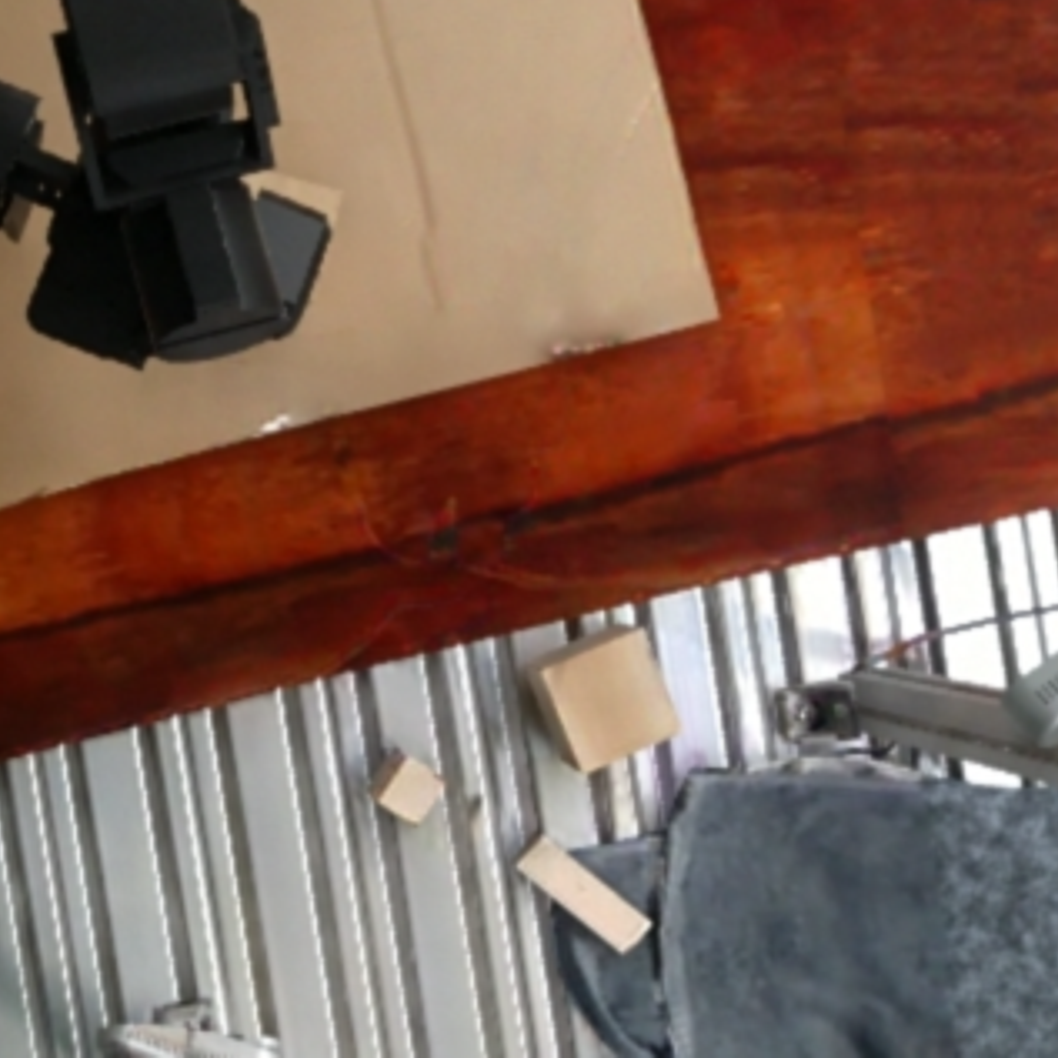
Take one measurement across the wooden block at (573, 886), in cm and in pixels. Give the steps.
True size ≈ 8.0 cm
Endpoints: (524, 846), (637, 938)
Size in the image = √((637 - 524)² + (938 - 846)²) = 146 px
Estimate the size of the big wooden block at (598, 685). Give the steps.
True size ≈ 7.0 cm
Endpoints: (579, 638), (627, 756)
Size in the image = √((627 - 579)² + (756 - 638)²) = 127 px
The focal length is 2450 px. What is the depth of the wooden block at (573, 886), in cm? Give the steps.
Distance from the camera = focal length × true size / size in the image = 2450 × 8.0 / 146 = 134.2 cm
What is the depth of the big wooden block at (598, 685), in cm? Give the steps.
Distance from the camera = focal length × true size / size in the image = 2450 × 7.0 / 127 = 135.0 cm
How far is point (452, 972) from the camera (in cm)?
133.7
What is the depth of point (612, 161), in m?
1.345
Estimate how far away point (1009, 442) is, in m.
1.374
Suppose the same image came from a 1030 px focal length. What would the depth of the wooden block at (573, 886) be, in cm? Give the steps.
Distance from the camera = focal length × true size / size in the image = 1030 × 8.0 / 146 = 56.4 cm
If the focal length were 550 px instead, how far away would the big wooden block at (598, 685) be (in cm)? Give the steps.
Distance from the camera = focal length × true size / size in the image = 550 × 7.0 / 127 = 30.3 cm
